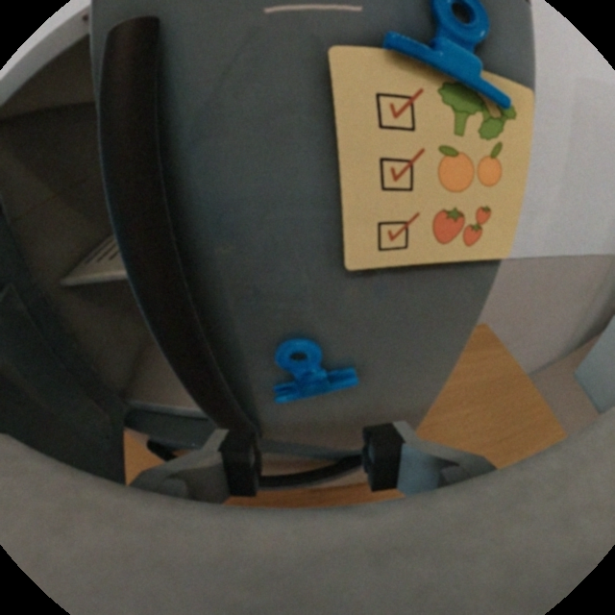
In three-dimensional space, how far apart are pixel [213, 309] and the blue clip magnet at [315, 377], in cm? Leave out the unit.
6.5
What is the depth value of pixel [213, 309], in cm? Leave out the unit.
11.9
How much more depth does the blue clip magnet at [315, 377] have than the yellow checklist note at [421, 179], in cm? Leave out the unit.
6.4
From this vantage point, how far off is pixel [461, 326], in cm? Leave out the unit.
13.7
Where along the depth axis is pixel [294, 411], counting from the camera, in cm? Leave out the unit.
18.0
